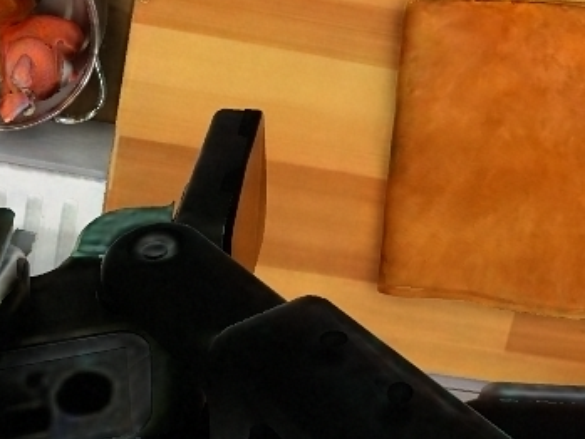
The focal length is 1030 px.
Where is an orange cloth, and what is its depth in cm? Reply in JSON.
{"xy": [493, 160], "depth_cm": 54.7}
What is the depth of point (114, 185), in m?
0.540
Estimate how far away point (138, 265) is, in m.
0.109
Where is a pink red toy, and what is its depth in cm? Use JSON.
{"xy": [49, 52], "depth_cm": 57.2}
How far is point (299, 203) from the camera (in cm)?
55.2
